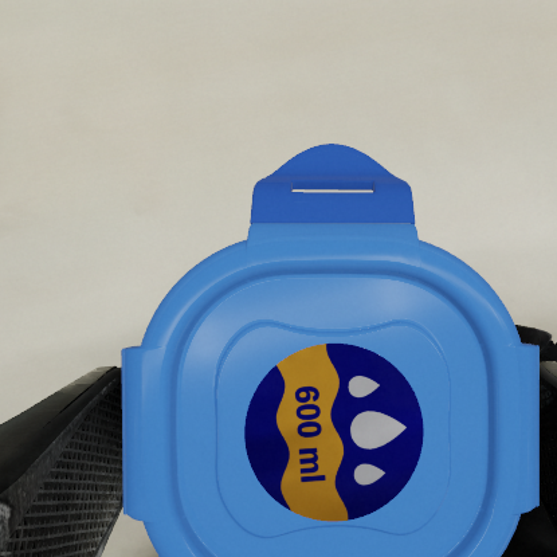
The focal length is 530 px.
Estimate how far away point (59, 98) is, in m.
0.27
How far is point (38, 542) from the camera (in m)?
0.08
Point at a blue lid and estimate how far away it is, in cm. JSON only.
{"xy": [368, 487], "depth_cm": 10.9}
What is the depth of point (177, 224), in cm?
27.5
